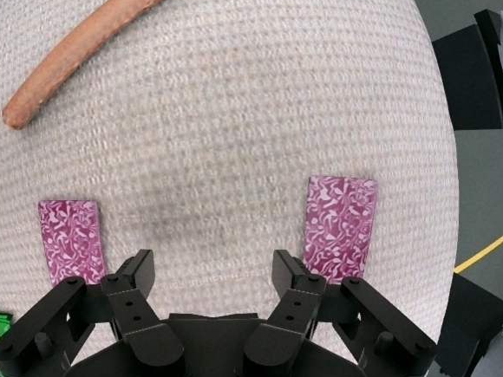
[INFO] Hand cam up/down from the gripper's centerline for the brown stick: up
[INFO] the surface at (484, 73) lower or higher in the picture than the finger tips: higher
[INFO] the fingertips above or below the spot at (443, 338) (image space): above
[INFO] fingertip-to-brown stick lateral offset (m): left by 0.070
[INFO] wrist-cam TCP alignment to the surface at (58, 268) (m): left by 0.130, then down by 0.022
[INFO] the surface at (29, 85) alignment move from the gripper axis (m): left by 0.132, then up by 0.122
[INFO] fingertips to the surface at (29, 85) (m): 0.180
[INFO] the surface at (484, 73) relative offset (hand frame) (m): right by 0.340, then up by 0.194, then forward by 0.042
